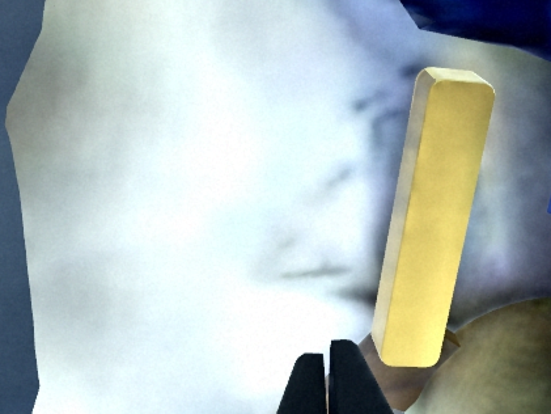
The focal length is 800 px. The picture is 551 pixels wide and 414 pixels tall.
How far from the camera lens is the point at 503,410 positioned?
22.5 centimetres

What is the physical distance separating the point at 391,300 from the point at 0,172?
0.417 ft

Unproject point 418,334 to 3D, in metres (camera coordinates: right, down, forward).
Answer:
(0.041, 0.036, 0.228)

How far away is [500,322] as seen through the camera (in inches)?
9.82

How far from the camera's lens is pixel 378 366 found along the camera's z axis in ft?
0.826

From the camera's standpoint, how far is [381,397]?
0.295ft

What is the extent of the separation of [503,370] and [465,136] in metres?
0.074

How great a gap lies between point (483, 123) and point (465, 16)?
1.27 inches

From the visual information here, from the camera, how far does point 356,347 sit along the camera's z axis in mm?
102

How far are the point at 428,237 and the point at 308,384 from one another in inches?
4.92

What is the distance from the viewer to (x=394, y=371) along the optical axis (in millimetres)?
254

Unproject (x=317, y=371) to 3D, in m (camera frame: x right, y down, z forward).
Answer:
(0.005, 0.020, 0.101)

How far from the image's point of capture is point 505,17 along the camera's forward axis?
0.182 meters

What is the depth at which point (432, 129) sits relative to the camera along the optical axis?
204 mm
